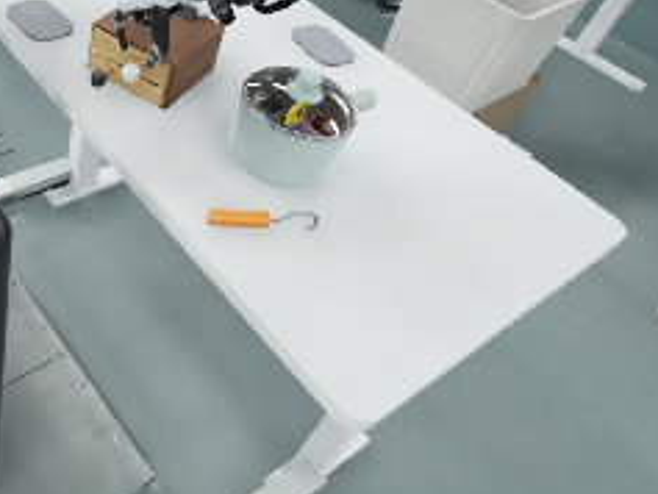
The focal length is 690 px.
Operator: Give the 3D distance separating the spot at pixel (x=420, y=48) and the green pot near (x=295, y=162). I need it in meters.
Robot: 1.4
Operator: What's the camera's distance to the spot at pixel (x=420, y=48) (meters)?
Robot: 2.2
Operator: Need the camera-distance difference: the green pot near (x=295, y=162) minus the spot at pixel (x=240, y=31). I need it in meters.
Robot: -0.3
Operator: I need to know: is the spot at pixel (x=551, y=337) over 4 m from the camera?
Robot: No.
